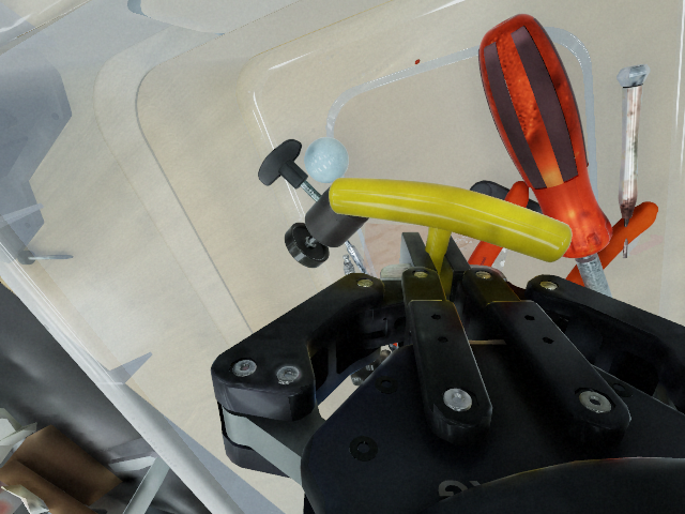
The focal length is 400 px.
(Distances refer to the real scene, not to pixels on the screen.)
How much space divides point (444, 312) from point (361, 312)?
26 mm

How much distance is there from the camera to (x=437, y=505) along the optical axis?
0.152 feet

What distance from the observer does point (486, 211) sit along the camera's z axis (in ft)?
0.422

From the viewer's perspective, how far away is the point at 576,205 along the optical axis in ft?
0.596

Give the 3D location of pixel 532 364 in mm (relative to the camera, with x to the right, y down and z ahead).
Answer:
(40, 23, 85)

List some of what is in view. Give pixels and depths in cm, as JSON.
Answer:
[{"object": "yellow hex key", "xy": [517, 224], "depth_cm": 12.7}, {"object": "small pale blue ball", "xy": [324, 166], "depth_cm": 20.6}, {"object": "small screwdriver", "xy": [626, 196], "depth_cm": 18.8}]

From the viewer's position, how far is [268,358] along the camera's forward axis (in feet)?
0.298

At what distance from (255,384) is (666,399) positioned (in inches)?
3.73

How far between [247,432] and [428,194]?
9.0 centimetres

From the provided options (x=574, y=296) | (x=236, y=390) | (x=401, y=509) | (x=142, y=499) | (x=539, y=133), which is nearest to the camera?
(x=401, y=509)

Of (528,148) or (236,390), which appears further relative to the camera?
(528,148)

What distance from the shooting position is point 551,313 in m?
0.120

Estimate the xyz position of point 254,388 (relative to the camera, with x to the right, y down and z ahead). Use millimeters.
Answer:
(-18, 27, 83)

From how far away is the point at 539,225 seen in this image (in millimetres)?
126

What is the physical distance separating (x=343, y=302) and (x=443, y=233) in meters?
0.050

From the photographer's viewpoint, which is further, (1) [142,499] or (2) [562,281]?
(1) [142,499]

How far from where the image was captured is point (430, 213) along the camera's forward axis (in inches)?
5.30

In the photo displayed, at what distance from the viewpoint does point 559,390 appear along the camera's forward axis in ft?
0.252
